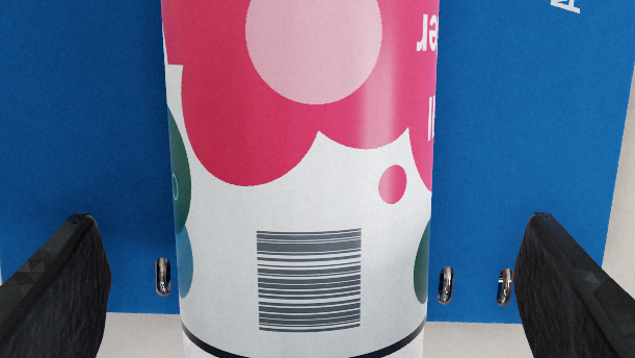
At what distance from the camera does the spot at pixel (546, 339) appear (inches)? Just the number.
4.9
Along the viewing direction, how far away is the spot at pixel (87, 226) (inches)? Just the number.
5.2
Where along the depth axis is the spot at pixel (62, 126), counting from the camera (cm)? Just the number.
16.8
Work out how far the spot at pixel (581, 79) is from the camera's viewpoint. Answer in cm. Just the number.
16.9
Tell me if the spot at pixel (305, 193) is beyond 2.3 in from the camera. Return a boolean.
true
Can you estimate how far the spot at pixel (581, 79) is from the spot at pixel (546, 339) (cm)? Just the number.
8.3
